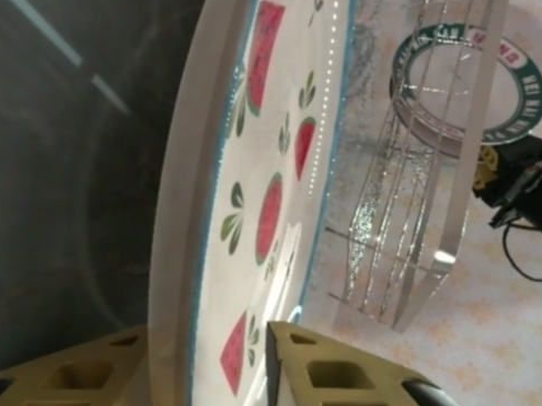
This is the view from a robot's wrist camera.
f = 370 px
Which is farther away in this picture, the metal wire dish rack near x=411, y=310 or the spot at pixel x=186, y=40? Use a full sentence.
In terms of distance to the camera, between the metal wire dish rack near x=411, y=310 and the spot at pixel x=186, y=40 the larger belongs to the metal wire dish rack near x=411, y=310.
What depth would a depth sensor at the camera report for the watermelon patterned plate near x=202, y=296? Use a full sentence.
The depth of the watermelon patterned plate near x=202, y=296 is 9.0 cm.
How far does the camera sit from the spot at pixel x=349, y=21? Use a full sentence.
In camera coordinates, the spot at pixel x=349, y=21 has a depth of 19.0 cm.
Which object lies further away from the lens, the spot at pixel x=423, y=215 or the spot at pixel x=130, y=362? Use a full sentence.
Out of the spot at pixel x=423, y=215 and the spot at pixel x=130, y=362, the one further from the camera is the spot at pixel x=423, y=215.
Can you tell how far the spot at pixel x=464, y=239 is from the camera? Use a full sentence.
The depth of the spot at pixel x=464, y=239 is 92.8 cm.
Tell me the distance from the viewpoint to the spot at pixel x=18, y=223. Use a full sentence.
The spot at pixel x=18, y=223 is at a depth of 6.3 cm.
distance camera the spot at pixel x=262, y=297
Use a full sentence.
In camera coordinates, the spot at pixel x=262, y=297 has a depth of 18.0 cm.
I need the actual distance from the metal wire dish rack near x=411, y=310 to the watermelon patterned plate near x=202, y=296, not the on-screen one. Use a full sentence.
The distance of the metal wire dish rack near x=411, y=310 from the watermelon patterned plate near x=202, y=296 is about 42.7 cm.
